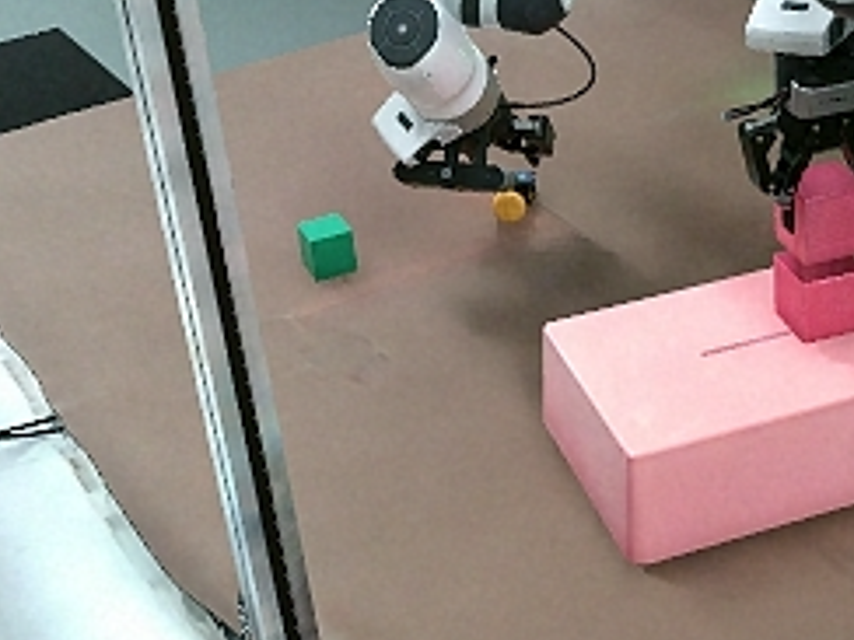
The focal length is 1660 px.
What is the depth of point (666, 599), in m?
1.305
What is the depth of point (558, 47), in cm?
236.6
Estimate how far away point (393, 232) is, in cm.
189.8
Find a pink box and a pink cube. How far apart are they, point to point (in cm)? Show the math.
Pink box: pixel (666, 400), depth ≈ 136.6 cm
Pink cube: pixel (838, 197), depth ≈ 136.4 cm
Difference across the image ≈ 21.8 cm
Depth difference = 136.6 - 136.4 = 0.2 cm
Total distance = √(difference across the image² + depth difference²) = √(21.8² + 0.2²) = 21.8 cm
